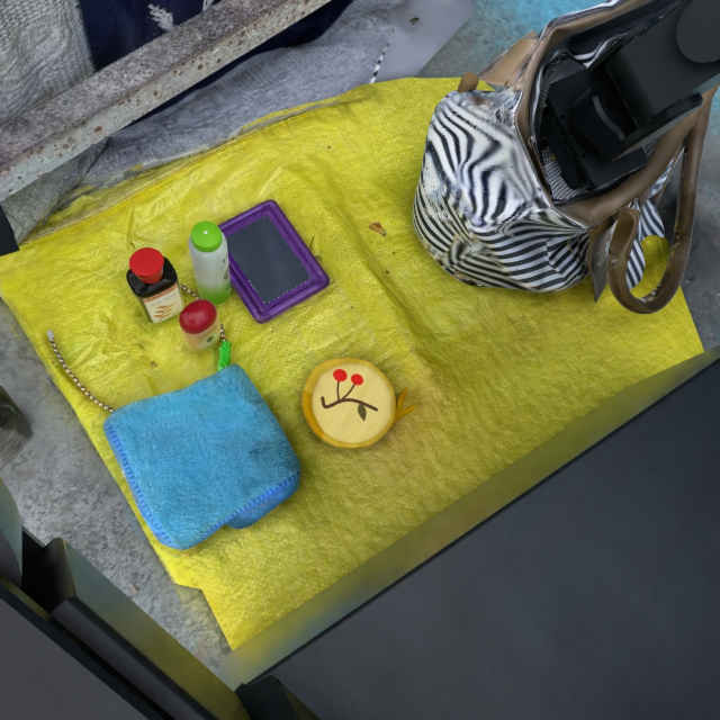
Does the round pouch seen at (359, 392) lie beyond 300 millimeters of the camera? Write 1 for yes and 0 for no.
=> 1
Estimate depth: the blue towel seen at (215, 458). Report lengths in millimetres.
=> Its depth is about 592 millimeters.
Is it the point at (296, 141) or the black bottle seen at (171, 303) that's closer to the camera?
=> The black bottle seen at (171, 303) is closest.
The white green cylindrical container seen at (214, 264) vs the purple framed mirror seen at (269, 288), which is nearer the lens?
=> The white green cylindrical container sits closer.
